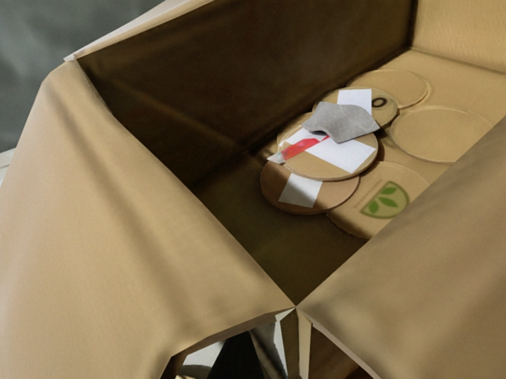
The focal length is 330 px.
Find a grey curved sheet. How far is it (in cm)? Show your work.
Location: (362, 123)
Edges: (306, 120), (379, 128)
Apparent span = √((379 - 306)² + (128 - 120)²) = 73 px
Actual span ≈ 4.5 cm
Distance from the camera = focal length × actual span / apparent span = 330 × 4.5 / 73 = 20.3 cm
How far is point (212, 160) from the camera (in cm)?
20.3
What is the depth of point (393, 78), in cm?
24.3
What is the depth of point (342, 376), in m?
0.11
